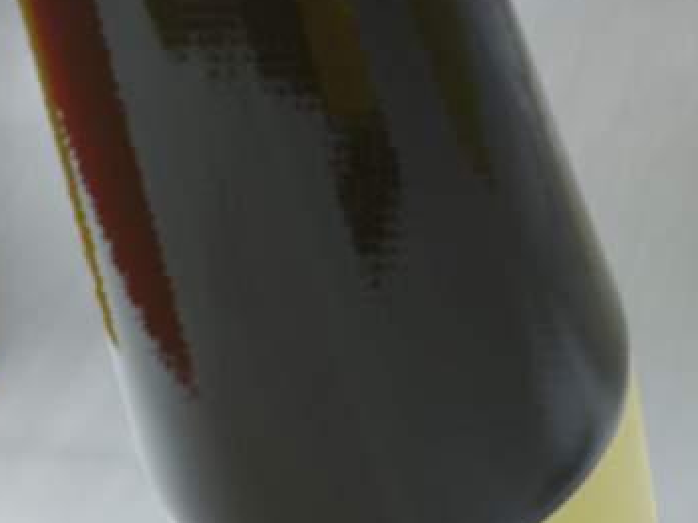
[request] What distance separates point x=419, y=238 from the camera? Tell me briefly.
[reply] Looking through the camera, point x=419, y=238 is about 13.1cm away.
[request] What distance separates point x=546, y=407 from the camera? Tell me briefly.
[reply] Looking through the camera, point x=546, y=407 is about 14.9cm away.
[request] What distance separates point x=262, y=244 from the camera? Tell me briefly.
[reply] Looking through the camera, point x=262, y=244 is about 12.9cm away.
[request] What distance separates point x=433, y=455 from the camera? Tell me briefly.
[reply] Looking through the camera, point x=433, y=455 is about 14.4cm away.
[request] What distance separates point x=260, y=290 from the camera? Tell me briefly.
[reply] Looking through the camera, point x=260, y=290 is about 13.2cm away.
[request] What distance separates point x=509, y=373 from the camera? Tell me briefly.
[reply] Looking through the camera, point x=509, y=373 is about 14.4cm away.
